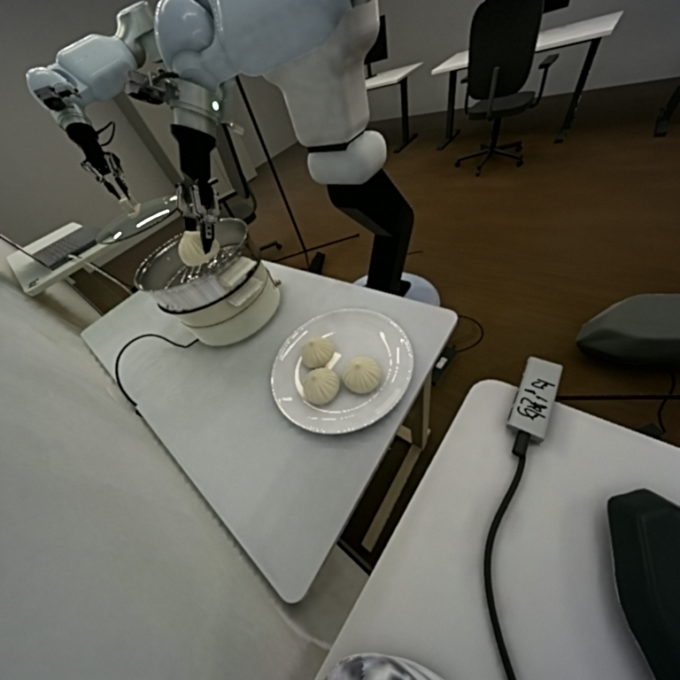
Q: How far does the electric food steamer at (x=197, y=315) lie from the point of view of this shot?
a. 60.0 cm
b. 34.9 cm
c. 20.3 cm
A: a.
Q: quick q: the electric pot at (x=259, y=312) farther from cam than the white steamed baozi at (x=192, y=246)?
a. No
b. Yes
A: b.
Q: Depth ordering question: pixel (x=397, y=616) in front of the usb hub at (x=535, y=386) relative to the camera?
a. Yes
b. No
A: a.
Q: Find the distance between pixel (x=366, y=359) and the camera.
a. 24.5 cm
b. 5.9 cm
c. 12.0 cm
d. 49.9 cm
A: d.
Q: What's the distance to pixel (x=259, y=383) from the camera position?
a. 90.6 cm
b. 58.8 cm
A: b.
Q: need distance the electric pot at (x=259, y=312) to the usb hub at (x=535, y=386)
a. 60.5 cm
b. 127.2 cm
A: a.
